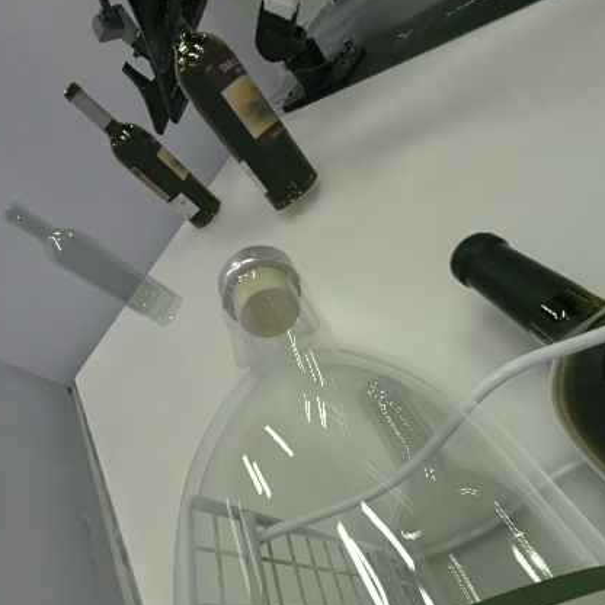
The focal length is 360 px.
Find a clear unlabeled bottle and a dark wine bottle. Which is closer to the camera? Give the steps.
Clear unlabeled bottle: at (67, 250), depth: about 48.1 cm
Dark wine bottle: at (231, 83), depth: about 40.6 cm
Comparison: 40.6 < 48.1
Answer: dark wine bottle
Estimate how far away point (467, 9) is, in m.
0.467
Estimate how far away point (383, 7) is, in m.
0.690
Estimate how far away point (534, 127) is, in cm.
29.5
